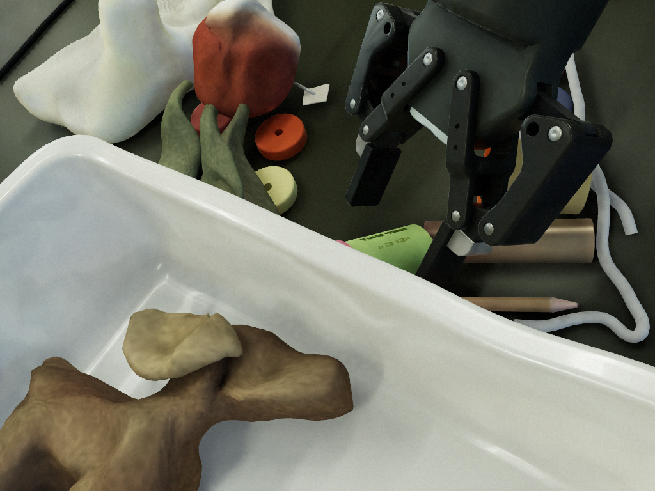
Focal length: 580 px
**Not the pixel distance, the real one: how far is the white cord seen at [600, 182] from the orange-red disc seen at [269, 139]? (in millimeters) Answer in a sentence.**
In the real scene, the white cord seen at [600, 182] and the orange-red disc seen at [269, 139] are separated by 218 mm, point to point.

**how much deeper in the frame is the red plush toy seen at [258, 71] than the brown plush toy seen at [119, 433]
(in millimeters) Answer in a sentence.**
Relative to the camera, the red plush toy seen at [258, 71] is deeper than the brown plush toy seen at [119, 433] by 116 mm.

**Estimate how far from the lens the wooden stick seen at [516, 307] is. (in millimeters) Answer in a sentence.**
From where the picture was taken, the wooden stick seen at [516, 307] is about 310 mm away.

**Kindly provide the distance between the brown plush toy seen at [119, 433] and the red plush toy seen at [258, 71]. (in millimeters) Answer in a sentence.**
The actual distance between the brown plush toy seen at [119, 433] and the red plush toy seen at [258, 71] is close to 239 mm.

**Let me check the distance from the point at [547, 28] to the black cable seen at [22, 49]. (in millimeters) Answer in a sentence.**
The 3D distance between the point at [547, 28] and the black cable seen at [22, 49] comes to 520 mm.

